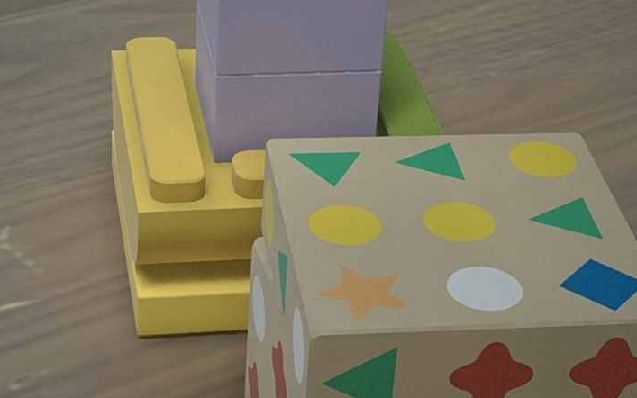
Q: Can you estimate how far point (205, 13) is from point (81, 339) in inches? A rough figure will do.
A: 3 inches
Q: How much distance lies between point (272, 136) and point (588, 111), point to point in inches? A rough figure will do.
A: 5 inches
Q: the camera and point (272, 136) more than 23 inches apart?
A: No
Q: Which of the two, point (556, 284) or point (588, 111), is further from the camera?
A: Point (588, 111)
Q: Report the depth value at point (81, 339). In inches, please. A rough figure will do.
A: 14 inches
Q: Under 7 inches from the camera, point (205, 13)?
A: No
Q: Let me know the depth of point (520, 174). In inches, please. A rough figure will do.
A: 12 inches
Q: Estimate the camera's range to point (185, 252). In inches, please. A rough figure will do.
A: 13 inches
